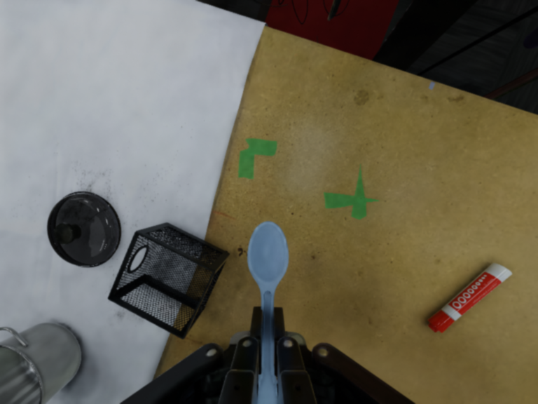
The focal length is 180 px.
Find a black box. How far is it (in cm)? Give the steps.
Location: (114, 298)
Edge pixels: (124, 256), (209, 297)
Apparent span = √((209 − 124)² + (297 − 256)²) = 94 px
Physical span ≈ 11.9 cm
Distance from the camera = focal length × physical span ÷ apparent span = 180 × 11.9 ÷ 94 = 22.8 cm
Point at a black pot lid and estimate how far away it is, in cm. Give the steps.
Location: (71, 223)
Edge pixels: (84, 191), (84, 267)
Apparent span = 267 − 191 = 76 px
Physical span ≈ 11.8 cm
Distance from the camera = focal length × physical span ÷ apparent span = 180 × 11.8 ÷ 76 = 27.9 cm
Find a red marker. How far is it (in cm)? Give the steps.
Location: (451, 308)
Edge pixels: (447, 314), (504, 267)
Apparent span = √((504 − 447)² + (314 − 267)²) = 74 px
Physical span ≈ 9.3 cm
Distance from the camera = focal length × physical span ÷ apparent span = 180 × 9.3 ÷ 74 = 22.6 cm
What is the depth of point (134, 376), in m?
0.303
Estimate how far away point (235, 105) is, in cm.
25.6
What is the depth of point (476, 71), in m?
0.870
